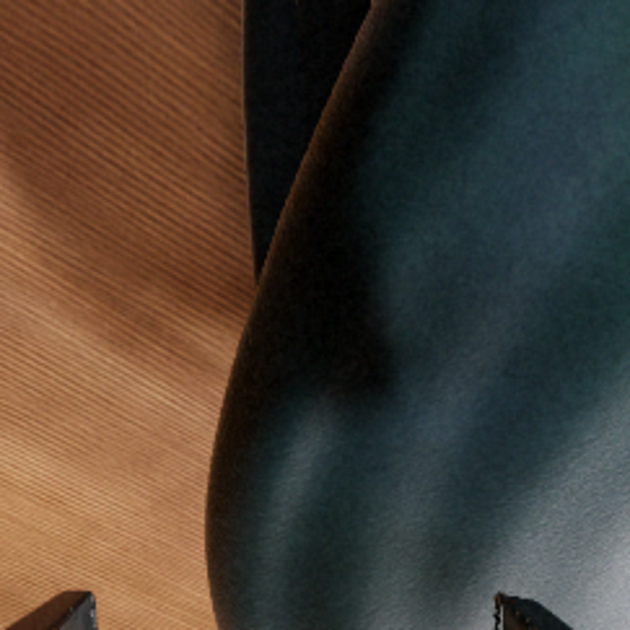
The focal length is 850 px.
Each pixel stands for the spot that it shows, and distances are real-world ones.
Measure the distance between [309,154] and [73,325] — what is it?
0.145 metres

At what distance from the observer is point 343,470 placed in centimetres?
11.4

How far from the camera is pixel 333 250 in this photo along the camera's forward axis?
8.6 cm

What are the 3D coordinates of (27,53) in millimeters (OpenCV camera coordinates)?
(-60, -55, 176)

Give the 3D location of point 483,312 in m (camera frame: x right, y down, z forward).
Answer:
(0.018, 0.000, 0.091)

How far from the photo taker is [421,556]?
0.418ft

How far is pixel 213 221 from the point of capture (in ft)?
0.658

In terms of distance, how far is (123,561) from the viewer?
273mm

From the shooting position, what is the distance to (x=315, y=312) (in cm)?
9.2

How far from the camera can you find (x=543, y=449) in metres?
0.105

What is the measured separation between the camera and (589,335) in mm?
91

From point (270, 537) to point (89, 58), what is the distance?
0.109 m

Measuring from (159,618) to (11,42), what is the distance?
194 millimetres

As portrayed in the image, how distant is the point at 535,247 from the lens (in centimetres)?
8.4

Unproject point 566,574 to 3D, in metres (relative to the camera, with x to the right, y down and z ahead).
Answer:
(0.039, 0.040, 0.134)
